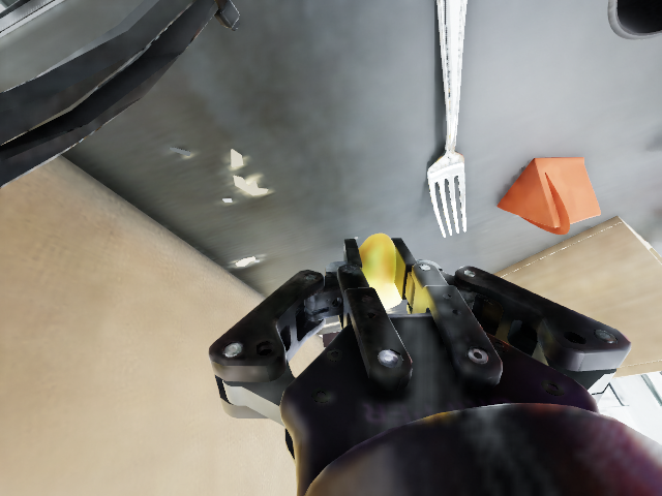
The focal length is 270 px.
Input: what is distance of the fork located at x=451, y=22 to the camera
Use mm. Leave out the unit.
Output: 114
Input: what is distance of point x=206, y=316 to the camera
Use mm. Leave out the unit.
Output: 224
Input: what is distance of point x=543, y=86 to the camera
Use mm. Leave out the unit.
Output: 148
Input: what is distance of point x=53, y=56 to the camera
Use mm. Leave out the unit.
Output: 111
Input: what is distance of point x=327, y=276 to the camera
Use mm. Leave out the unit.
Output: 131
